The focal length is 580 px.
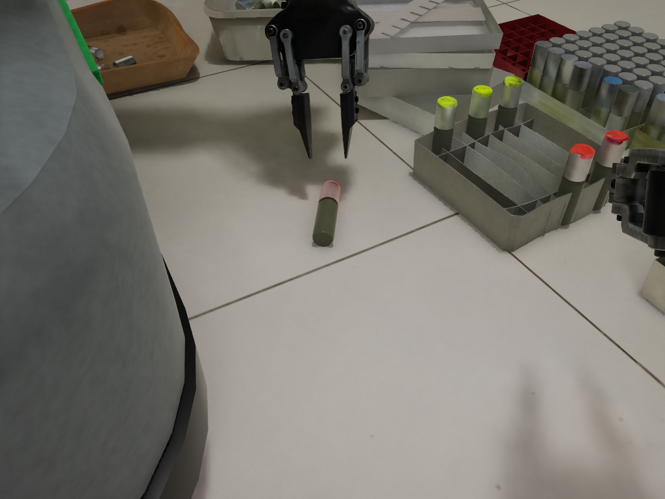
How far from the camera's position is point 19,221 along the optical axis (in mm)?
177

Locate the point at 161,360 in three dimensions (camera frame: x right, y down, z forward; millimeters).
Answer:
(-78, 50, 262)

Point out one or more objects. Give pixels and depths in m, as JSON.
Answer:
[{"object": "vial", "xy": [321, 233], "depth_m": 0.515}]

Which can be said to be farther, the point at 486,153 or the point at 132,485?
the point at 486,153

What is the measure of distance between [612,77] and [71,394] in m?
0.605

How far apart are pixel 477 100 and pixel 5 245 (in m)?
0.495

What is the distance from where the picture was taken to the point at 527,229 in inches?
19.96

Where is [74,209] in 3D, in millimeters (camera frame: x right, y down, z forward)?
(-88, -14, 197)

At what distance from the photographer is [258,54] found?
80.3 cm

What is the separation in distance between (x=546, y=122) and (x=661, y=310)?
9.53 inches

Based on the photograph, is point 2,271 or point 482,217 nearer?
point 2,271

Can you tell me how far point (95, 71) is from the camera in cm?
30.0

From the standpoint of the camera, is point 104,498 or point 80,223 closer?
point 80,223

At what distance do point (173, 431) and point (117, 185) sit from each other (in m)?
0.128

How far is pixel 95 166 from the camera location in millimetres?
216

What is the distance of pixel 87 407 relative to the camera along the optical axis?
0.203 meters

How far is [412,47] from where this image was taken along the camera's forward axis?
62.8 cm

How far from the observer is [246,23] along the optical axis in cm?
76.7
